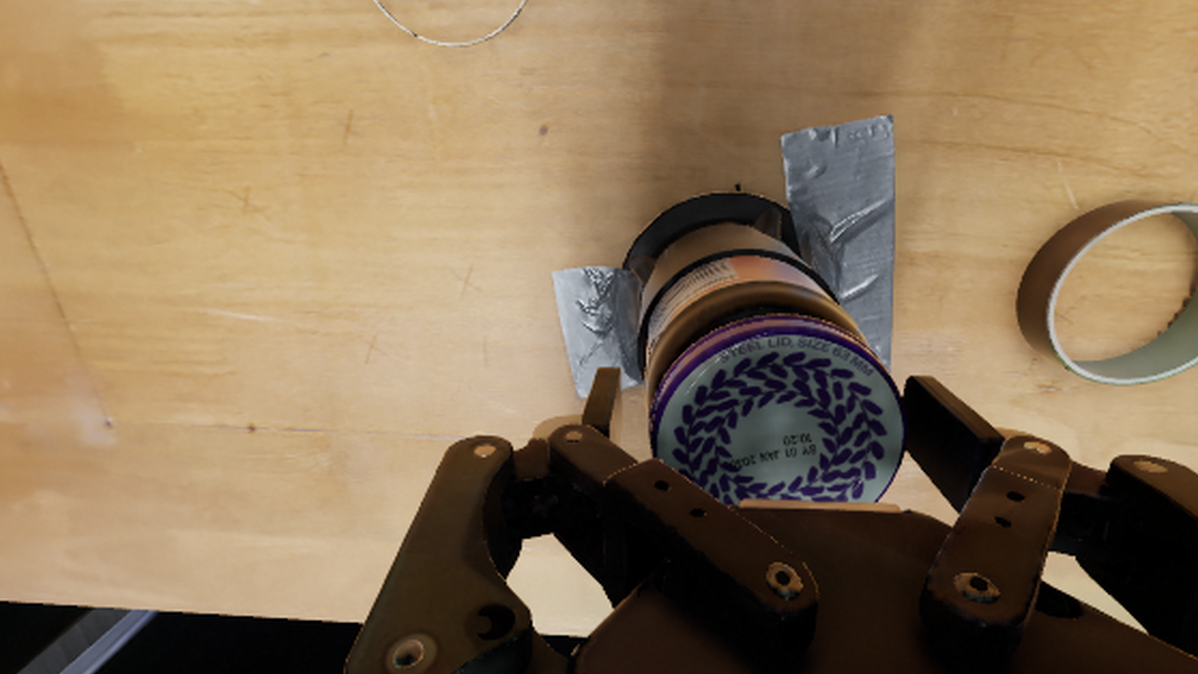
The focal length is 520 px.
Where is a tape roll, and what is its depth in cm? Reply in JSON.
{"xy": [1186, 338], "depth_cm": 24.1}
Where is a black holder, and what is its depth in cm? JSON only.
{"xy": [653, 245], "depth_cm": 24.8}
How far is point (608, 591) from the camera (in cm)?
10.4
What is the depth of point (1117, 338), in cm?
25.7
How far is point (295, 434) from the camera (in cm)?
30.2
